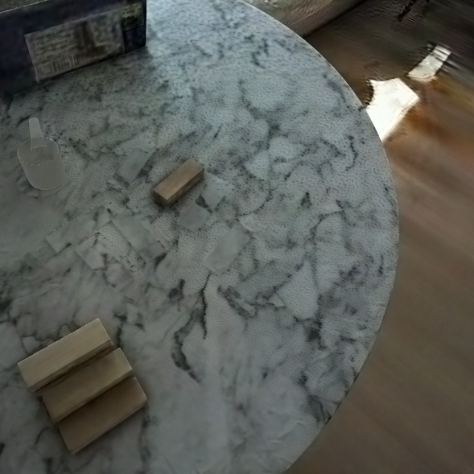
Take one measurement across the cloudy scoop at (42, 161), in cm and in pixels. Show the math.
Real size ≈ 7.6 cm
Endpoints: (30, 134), (54, 188)
Size in the image = √((54 - 30)² + (188 - 134)²) = 59 px
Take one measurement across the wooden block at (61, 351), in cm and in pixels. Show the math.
Real size ≈ 2.8 cm
Endpoints: (56, 341), (71, 368)
Size in the image = √((71 - 56)² + (368 - 341)²) = 31 px
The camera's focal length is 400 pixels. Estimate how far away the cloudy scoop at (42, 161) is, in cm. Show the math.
Depth = focal length · real size / size in the image = 400 · 7.6 / 59 = 51.5 cm
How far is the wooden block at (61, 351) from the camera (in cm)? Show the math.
Depth = focal length · real size / size in the image = 400 · 2.8 / 31 = 36.1 cm
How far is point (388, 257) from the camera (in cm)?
52.1
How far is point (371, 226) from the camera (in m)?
0.546
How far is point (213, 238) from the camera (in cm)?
50.1
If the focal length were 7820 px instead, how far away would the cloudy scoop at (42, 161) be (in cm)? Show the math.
Depth = focal length · real size / size in the image = 7820 · 7.6 / 59 = 1007.3 cm
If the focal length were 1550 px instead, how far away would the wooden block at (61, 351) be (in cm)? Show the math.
Depth = focal length · real size / size in the image = 1550 · 2.8 / 31 = 140.0 cm
